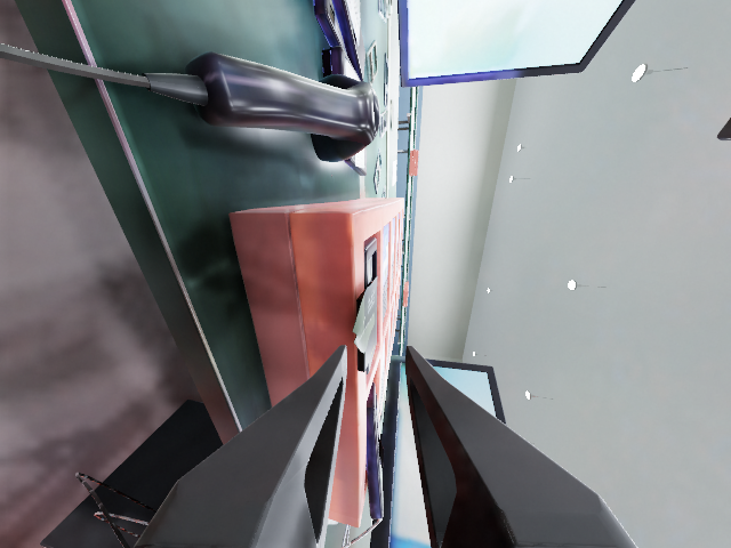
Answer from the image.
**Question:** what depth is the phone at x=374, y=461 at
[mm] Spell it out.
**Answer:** two hundred two millimetres

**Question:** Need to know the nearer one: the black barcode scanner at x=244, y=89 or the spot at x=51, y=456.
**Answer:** the black barcode scanner at x=244, y=89

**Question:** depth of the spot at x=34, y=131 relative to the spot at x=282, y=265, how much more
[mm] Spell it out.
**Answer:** three hundred seventy-six millimetres

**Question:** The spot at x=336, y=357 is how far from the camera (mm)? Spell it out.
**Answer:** ninety-two millimetres

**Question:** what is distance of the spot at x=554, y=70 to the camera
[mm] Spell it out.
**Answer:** three hundred nineteen millimetres

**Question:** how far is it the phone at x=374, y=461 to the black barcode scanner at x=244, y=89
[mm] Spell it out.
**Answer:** two hundred eighty-six millimetres

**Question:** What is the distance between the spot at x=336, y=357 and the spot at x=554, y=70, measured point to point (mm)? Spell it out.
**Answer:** five hundred millimetres

